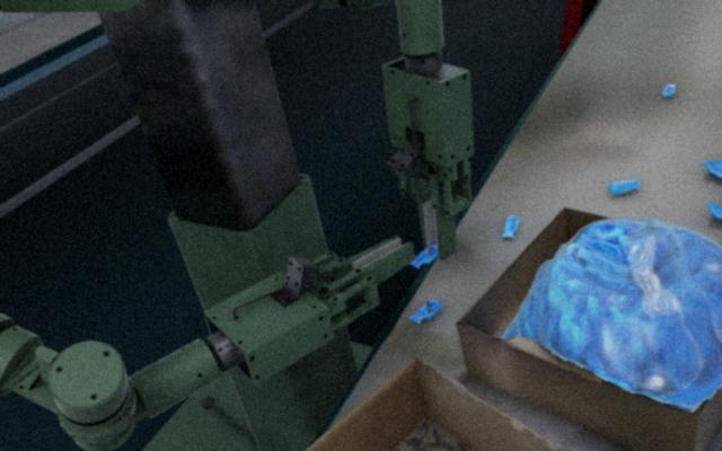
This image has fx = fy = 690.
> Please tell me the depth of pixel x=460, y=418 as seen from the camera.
approximately 2.2 feet
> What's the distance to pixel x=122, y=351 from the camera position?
approximately 6.7 feet
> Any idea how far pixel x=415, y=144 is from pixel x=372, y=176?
approximately 6.3 feet
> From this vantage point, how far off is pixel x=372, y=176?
approximately 8.7 feet
